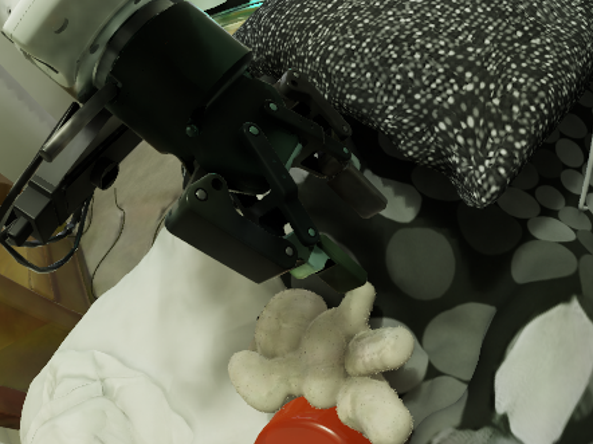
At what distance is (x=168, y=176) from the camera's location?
1721mm

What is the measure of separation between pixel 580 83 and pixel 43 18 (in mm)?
381

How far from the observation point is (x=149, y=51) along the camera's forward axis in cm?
15.4

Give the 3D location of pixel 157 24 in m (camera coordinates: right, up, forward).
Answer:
(-0.061, 0.091, 0.153)

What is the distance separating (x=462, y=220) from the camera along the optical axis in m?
0.35

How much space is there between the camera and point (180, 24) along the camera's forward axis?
0.520 feet

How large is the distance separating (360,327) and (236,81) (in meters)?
0.20

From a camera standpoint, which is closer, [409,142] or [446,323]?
[409,142]

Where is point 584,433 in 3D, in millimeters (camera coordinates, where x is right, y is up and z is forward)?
(217, -151, 201)

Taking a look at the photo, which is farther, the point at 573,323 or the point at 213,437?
the point at 213,437

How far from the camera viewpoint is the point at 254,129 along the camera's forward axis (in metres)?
0.19

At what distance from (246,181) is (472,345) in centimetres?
25.7

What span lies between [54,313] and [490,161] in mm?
1322

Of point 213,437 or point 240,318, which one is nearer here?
point 213,437

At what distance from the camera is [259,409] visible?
0.29 m

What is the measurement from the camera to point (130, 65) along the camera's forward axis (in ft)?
0.51

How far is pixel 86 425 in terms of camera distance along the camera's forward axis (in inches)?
13.82

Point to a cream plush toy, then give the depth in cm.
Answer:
(319, 350), 29.2 cm
